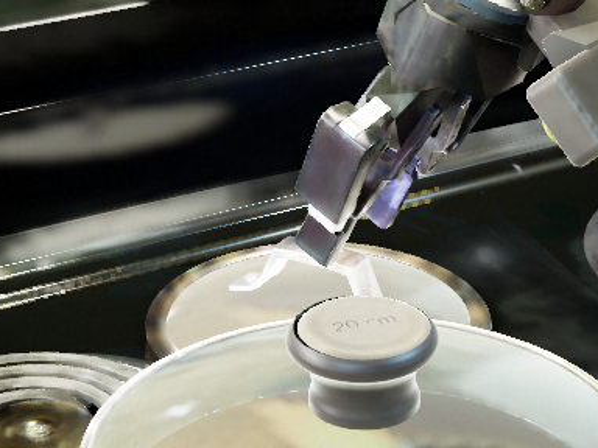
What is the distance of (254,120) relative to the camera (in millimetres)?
1124

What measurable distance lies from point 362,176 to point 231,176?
0.805ft

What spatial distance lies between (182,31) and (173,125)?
0.187ft

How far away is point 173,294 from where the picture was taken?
103.7 cm

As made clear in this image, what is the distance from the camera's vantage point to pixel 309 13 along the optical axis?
1155 millimetres

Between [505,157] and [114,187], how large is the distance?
0.837ft

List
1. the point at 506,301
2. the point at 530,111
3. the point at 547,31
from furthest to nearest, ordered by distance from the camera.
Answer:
1. the point at 530,111
2. the point at 506,301
3. the point at 547,31

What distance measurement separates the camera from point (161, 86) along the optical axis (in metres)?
1.089

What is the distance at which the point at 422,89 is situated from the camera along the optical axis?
88.4cm

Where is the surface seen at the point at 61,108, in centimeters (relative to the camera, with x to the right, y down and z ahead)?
(-12.7, -6.2, 106.3)

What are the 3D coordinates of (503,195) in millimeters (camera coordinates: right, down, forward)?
(121, -17, 1170)

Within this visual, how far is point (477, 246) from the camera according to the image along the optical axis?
1.109 metres

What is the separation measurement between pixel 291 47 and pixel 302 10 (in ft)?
0.110

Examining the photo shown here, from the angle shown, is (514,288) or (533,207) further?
(533,207)

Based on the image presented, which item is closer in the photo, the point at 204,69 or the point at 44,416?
the point at 44,416

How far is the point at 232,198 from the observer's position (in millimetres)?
1132

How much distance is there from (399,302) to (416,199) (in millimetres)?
454

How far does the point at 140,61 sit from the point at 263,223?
0.375 ft

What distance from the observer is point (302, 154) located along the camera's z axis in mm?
1148

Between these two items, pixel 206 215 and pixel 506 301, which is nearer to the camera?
pixel 506 301

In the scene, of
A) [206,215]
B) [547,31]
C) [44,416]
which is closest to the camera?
[547,31]

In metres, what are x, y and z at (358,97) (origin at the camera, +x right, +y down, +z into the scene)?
(0.035, -0.074, 1.154)

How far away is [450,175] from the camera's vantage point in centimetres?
118.3
